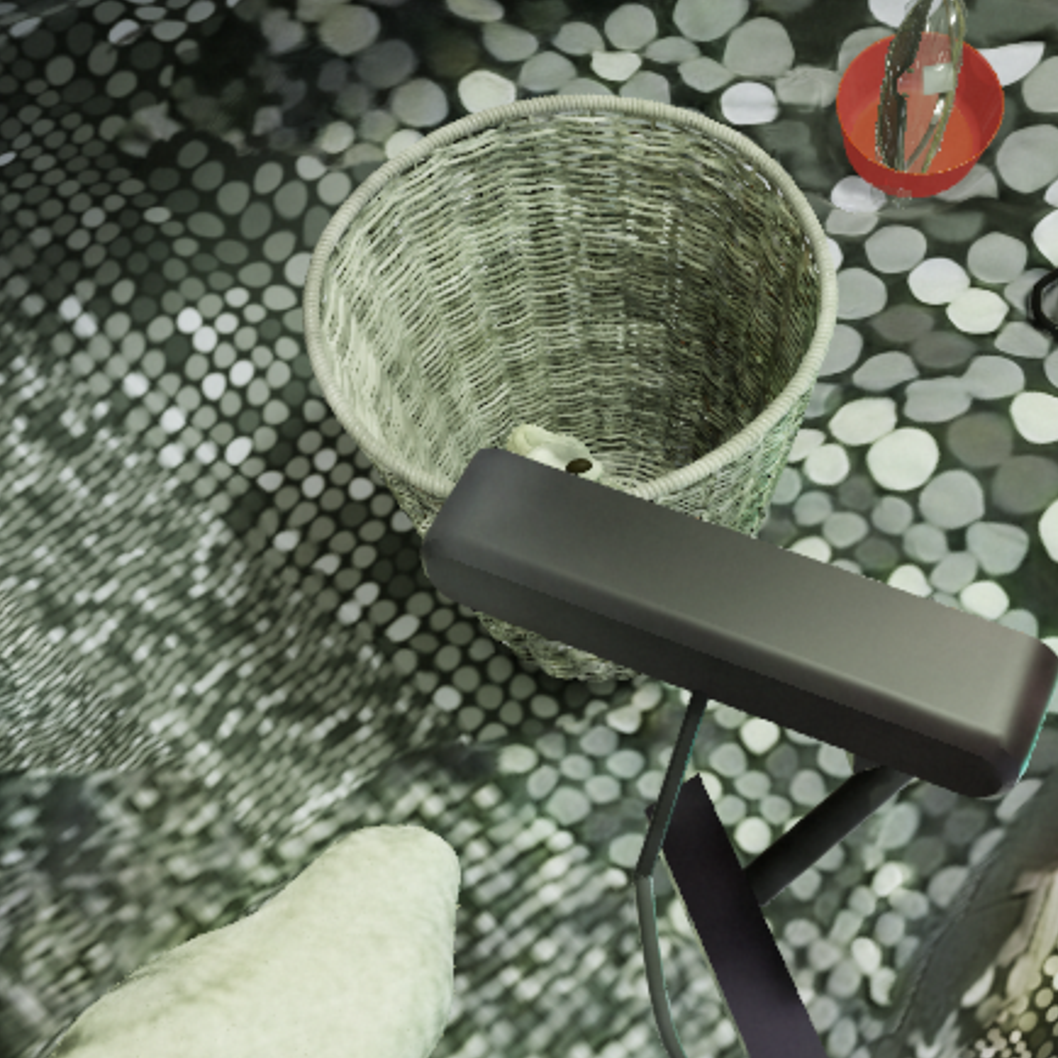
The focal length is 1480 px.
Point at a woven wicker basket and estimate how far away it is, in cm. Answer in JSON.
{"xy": [754, 464], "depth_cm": 77.2}
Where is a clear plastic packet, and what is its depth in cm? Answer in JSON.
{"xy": [903, 145], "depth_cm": 107.7}
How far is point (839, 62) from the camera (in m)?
1.16
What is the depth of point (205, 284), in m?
1.10
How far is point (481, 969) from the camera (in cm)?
93.7
